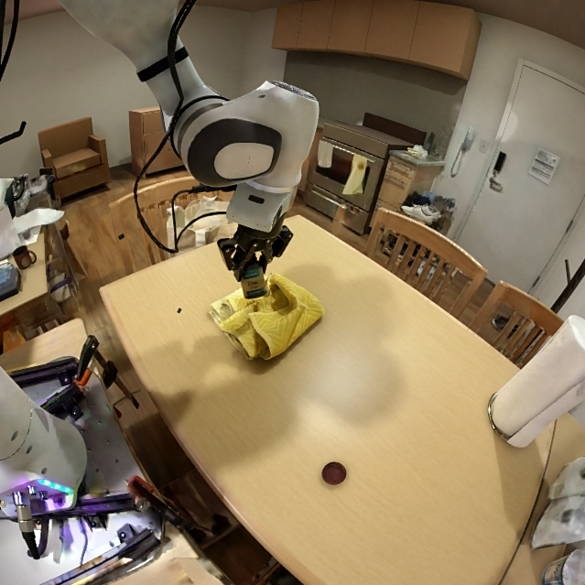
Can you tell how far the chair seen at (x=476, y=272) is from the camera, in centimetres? 82
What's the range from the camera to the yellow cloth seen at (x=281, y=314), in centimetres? 63
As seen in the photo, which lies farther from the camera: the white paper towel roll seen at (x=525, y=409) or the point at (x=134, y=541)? white paper towel roll seen at (x=525, y=409)
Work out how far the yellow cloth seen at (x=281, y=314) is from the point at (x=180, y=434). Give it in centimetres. 33
